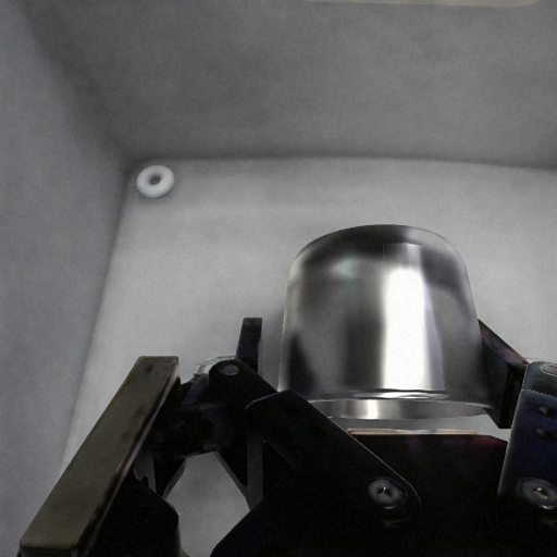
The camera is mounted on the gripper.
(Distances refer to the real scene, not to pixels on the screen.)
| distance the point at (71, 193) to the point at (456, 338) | 16 centimetres |
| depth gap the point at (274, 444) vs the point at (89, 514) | 2 centimetres |
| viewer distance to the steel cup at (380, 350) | 12 centimetres |
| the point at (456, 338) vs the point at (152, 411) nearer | the point at (152, 411) |
